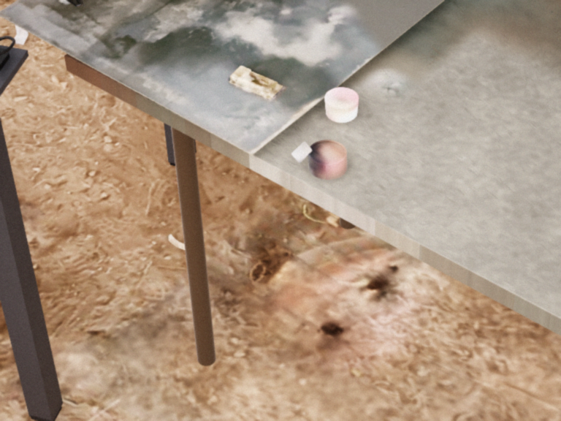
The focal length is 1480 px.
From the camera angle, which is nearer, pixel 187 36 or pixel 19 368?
pixel 187 36

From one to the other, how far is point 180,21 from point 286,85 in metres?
0.249

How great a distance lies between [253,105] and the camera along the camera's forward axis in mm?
2320

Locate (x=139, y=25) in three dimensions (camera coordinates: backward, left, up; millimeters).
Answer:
(-2476, 235, 309)

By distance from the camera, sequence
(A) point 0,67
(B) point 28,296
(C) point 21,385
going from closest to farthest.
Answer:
(A) point 0,67 → (B) point 28,296 → (C) point 21,385

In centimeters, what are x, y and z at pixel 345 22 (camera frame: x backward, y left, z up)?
(-246.4, -10.9, 31.3)

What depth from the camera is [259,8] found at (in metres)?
2.500

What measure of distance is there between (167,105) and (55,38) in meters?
0.266

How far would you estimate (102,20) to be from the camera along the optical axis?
249.0cm

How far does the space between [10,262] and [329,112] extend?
66.8 cm

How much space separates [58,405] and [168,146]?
727 millimetres

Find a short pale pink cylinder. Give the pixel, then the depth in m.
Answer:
(342, 106), 2.303 m

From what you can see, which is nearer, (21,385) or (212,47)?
(212,47)

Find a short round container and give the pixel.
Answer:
(327,165)

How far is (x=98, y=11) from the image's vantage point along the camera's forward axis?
8.232ft

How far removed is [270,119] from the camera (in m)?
2.295

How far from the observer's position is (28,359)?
2.794 metres

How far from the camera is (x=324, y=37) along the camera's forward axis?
7.994 ft

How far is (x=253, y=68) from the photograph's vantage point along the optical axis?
2.386 metres
